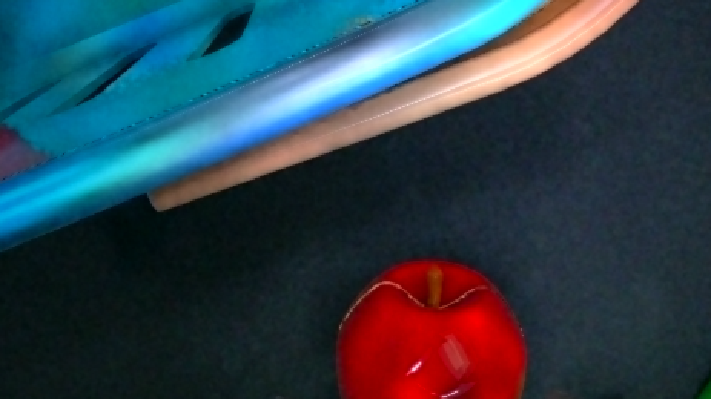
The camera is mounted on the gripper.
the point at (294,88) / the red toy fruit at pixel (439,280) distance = 0.115m
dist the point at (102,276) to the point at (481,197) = 0.121m
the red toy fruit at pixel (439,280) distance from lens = 0.212m
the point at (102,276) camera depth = 0.253m
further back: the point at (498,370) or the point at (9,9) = the point at (9,9)
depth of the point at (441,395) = 0.195m
